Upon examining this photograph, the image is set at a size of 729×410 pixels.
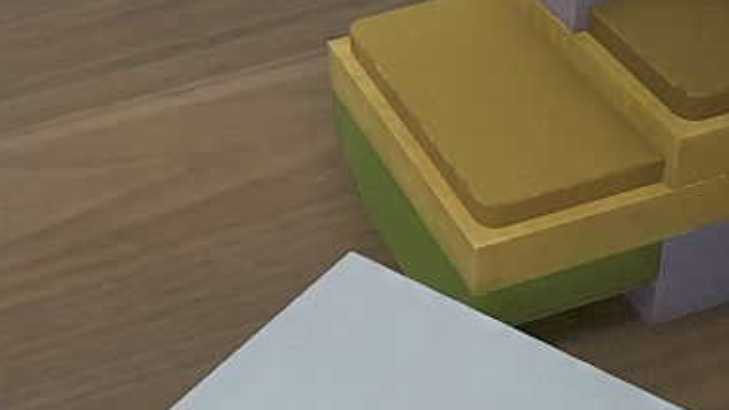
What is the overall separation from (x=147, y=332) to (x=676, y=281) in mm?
89

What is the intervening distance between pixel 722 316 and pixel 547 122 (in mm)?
46

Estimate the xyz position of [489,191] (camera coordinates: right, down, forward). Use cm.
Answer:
(1.8, -0.2, 18.6)

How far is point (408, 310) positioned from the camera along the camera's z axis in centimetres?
12.1

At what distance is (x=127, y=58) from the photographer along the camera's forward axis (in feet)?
0.933

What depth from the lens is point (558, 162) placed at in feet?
0.624

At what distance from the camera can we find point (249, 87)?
27.2 centimetres

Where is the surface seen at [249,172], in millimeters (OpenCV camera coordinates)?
(-23, -7, 248)

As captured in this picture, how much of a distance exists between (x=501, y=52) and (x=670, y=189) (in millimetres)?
40

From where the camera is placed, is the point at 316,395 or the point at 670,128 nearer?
the point at 316,395

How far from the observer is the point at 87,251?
0.759 feet

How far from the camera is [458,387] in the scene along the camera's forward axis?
4.43 inches

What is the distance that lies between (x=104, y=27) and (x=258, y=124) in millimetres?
59

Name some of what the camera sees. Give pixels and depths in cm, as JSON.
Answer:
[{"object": "green toy brick", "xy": [570, 293], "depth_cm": 19.7}, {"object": "large yellow block", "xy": [535, 166], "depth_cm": 19.0}]

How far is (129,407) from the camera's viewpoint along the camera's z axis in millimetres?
200

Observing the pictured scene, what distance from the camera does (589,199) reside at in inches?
7.45
